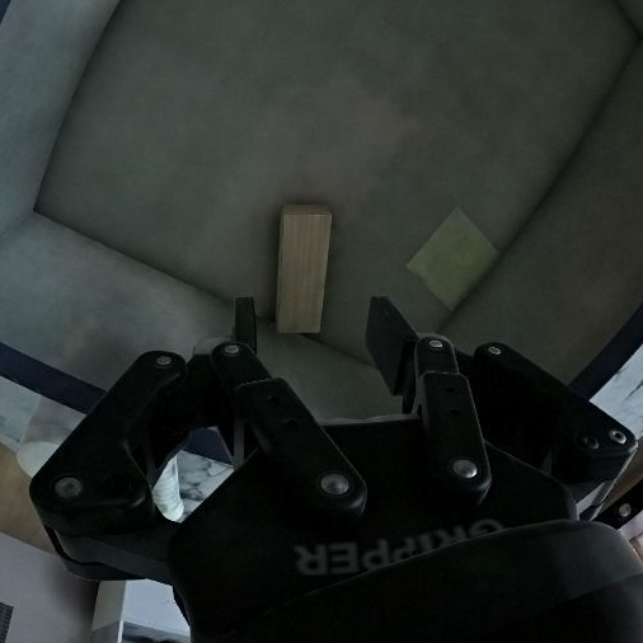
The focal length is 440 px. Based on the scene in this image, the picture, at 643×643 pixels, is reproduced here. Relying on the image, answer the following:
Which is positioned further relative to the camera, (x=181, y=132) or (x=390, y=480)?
(x=181, y=132)

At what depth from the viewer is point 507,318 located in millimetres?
249

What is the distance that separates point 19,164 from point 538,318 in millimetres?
276

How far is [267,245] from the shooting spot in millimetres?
241

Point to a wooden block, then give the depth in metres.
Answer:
(306, 281), 0.240 metres

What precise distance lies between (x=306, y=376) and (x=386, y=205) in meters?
0.105

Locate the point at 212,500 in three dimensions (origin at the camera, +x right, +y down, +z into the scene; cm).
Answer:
(-1.9, 3.4, 7.6)

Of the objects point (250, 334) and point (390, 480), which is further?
point (250, 334)

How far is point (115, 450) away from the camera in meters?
0.079

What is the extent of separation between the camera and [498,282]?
0.866ft

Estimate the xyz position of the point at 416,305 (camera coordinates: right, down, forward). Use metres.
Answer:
(0.061, -0.010, 0.281)

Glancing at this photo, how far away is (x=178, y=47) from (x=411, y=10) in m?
0.117

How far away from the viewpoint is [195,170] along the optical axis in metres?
0.209

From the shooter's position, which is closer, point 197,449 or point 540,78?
point 197,449

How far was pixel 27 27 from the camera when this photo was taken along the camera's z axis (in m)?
0.094

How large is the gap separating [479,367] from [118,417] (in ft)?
0.329

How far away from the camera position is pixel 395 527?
7.3cm

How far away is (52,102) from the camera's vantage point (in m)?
0.154
